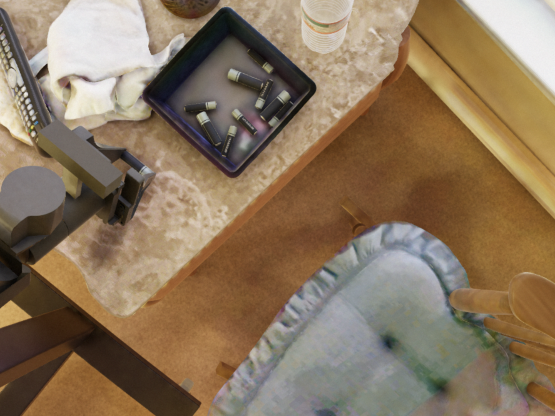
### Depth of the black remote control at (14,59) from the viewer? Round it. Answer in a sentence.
The z-distance from the camera to the black remote control at (14,59) is 0.80 meters.

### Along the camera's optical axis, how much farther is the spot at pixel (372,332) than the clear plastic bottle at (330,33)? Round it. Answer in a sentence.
The extra depth of the spot at pixel (372,332) over the clear plastic bottle at (330,33) is 0.19 meters.

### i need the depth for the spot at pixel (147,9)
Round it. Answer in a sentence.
The camera sees the spot at pixel (147,9) at a depth of 0.84 meters.

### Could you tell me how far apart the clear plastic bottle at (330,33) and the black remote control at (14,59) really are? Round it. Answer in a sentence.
Taking depth into account, the clear plastic bottle at (330,33) and the black remote control at (14,59) are 0.42 meters apart.

